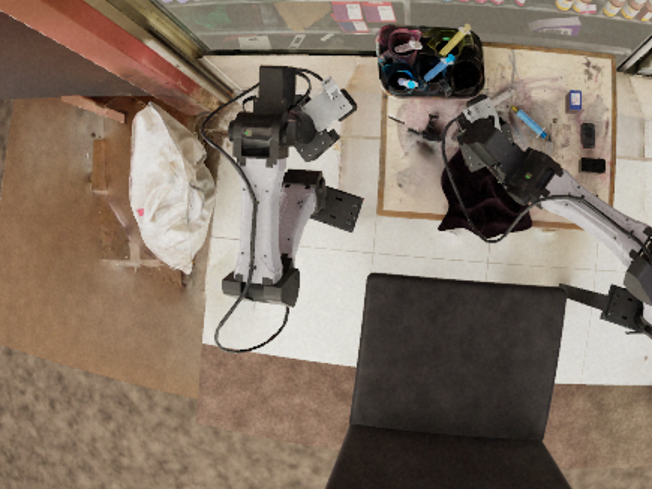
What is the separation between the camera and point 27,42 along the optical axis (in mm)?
1300

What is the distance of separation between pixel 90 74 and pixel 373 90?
1006 millimetres

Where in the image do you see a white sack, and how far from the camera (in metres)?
(177,194), 1.610 metres

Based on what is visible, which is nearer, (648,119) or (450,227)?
(450,227)

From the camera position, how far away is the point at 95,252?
6.465ft

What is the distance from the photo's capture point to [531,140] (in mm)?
1061

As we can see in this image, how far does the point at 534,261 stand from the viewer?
170.4cm

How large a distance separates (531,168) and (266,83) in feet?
1.424

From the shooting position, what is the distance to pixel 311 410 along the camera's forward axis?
1827 millimetres

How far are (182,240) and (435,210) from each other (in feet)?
3.131

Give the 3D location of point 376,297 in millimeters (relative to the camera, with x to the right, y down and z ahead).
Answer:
(132, 137, 1336)

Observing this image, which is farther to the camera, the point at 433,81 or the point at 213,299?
the point at 213,299

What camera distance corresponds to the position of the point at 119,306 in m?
1.952

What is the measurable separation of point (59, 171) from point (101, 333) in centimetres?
71.8

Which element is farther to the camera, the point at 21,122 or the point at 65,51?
the point at 21,122

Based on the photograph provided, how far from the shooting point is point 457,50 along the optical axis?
3.465 ft

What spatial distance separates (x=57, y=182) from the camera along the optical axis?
2004mm

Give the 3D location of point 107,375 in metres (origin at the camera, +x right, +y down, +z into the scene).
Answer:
(-0.883, 0.557, 1.962)
